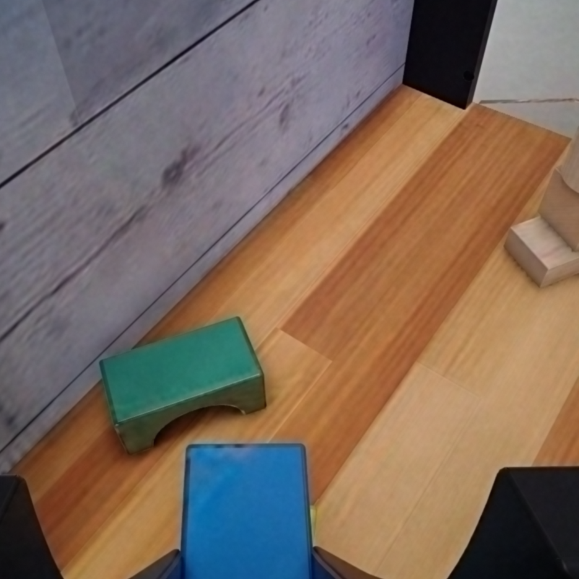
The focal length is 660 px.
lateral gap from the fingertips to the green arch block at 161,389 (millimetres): left: 31
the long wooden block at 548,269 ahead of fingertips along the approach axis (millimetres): 160
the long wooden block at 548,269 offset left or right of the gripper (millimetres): right: 142
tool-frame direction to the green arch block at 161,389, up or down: down
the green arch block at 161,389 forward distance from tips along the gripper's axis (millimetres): 103
